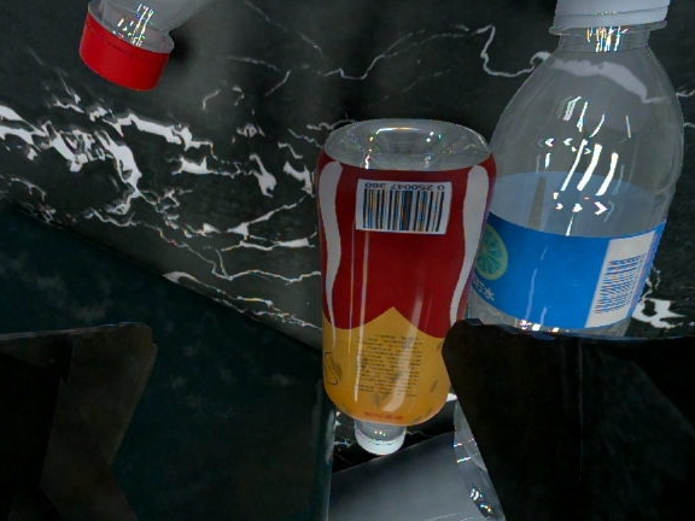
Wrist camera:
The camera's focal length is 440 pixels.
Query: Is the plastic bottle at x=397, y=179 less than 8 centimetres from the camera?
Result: No
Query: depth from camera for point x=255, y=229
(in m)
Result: 0.244 metres
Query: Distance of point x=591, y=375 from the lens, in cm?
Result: 7.8 centimetres
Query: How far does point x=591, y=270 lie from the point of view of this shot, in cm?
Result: 16.5 centimetres
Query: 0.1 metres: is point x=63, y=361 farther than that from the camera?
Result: No
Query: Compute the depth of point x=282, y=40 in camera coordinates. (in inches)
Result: 7.6 inches
